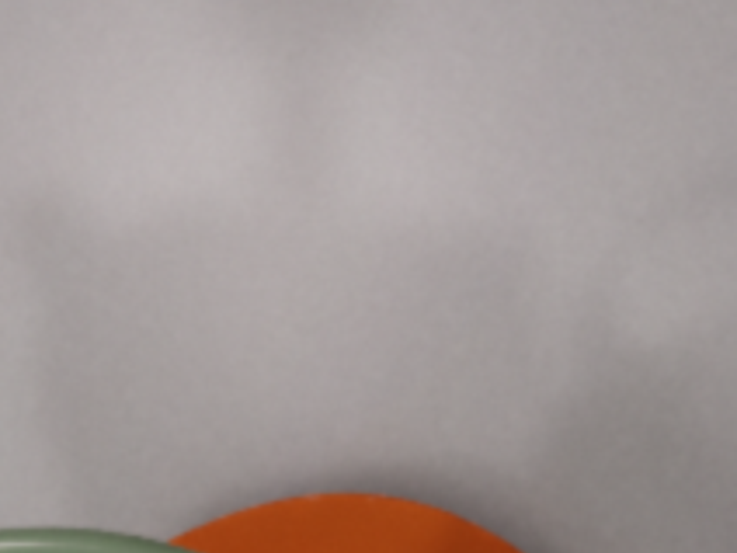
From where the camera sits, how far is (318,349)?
28.1 centimetres

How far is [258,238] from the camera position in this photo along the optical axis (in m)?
0.29

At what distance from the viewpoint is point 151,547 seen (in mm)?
96

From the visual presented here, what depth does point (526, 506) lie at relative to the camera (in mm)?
259

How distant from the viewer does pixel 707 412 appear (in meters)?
0.26

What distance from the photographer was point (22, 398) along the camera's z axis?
0.954 ft

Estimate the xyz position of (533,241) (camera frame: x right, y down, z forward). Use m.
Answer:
(0.045, -0.009, 0.280)

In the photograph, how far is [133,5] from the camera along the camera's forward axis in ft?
1.05

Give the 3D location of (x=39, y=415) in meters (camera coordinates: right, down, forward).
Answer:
(-0.089, 0.039, 0.288)

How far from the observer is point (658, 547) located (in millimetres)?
251

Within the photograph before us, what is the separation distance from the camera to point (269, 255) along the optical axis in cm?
29.1

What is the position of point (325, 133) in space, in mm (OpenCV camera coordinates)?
(-11, -39, 299)
